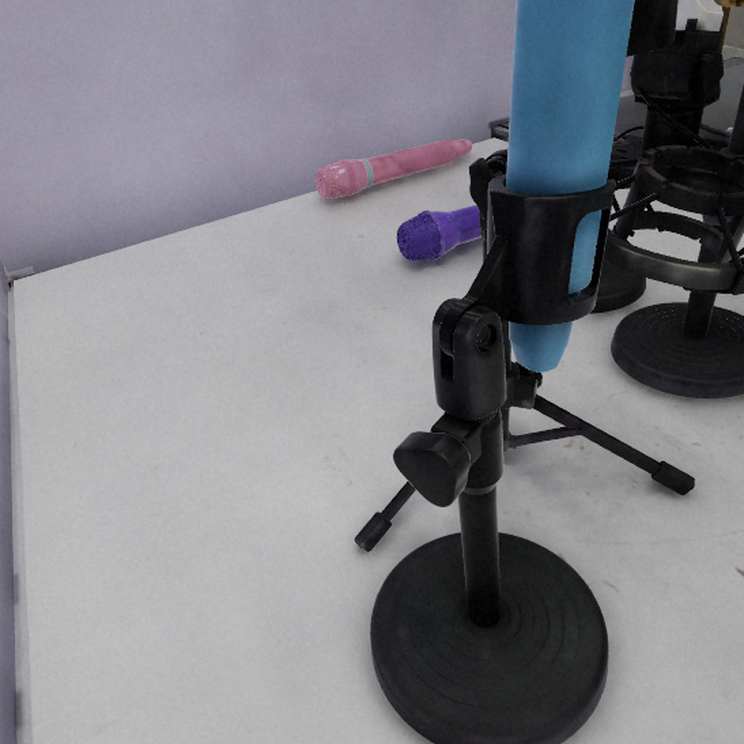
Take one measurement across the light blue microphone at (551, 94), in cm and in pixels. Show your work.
Real size ~ 3.2 cm
Edge pixels: (511, 92), (619, 99)
Size in the image = sqrt((619 - 511)**2 + (99 - 92)**2) = 108 px
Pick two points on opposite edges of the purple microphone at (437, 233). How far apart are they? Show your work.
Real size ~ 4.6 cm
Edge pixels: (436, 211), (440, 257)
Size in the image = sqrt((440 - 436)**2 + (257 - 211)**2) = 46 px
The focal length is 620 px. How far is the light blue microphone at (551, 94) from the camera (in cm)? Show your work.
Depth = focal length * real size / size in the image = 620 * 3.2 / 108 = 18.4 cm
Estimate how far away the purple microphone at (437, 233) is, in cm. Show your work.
Depth = focal length * real size / size in the image = 620 * 4.6 / 46 = 62.0 cm
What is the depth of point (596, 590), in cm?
33.0
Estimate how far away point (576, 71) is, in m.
0.178
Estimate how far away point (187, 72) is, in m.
0.775
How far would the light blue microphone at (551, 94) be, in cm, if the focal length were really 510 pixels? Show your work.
Depth = focal length * real size / size in the image = 510 * 3.2 / 108 = 15.1 cm
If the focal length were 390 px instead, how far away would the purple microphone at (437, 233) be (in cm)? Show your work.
Depth = focal length * real size / size in the image = 390 * 4.6 / 46 = 39.0 cm
